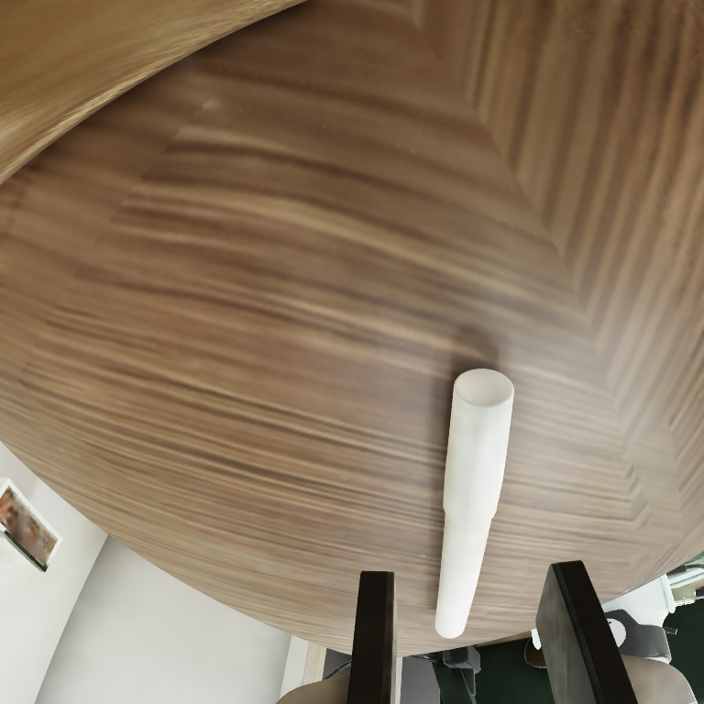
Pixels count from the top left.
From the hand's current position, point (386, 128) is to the left.
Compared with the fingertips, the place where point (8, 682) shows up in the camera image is lower.
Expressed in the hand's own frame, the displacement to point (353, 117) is 0.023 m left, 0.093 m up and 0.021 m forward.
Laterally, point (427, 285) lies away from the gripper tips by 0.009 m left.
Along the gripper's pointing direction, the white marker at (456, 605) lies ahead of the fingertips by 0.050 m.
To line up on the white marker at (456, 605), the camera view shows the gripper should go down.
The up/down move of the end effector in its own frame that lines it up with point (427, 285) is 0.060 m up.
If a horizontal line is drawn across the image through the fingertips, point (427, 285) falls above it.
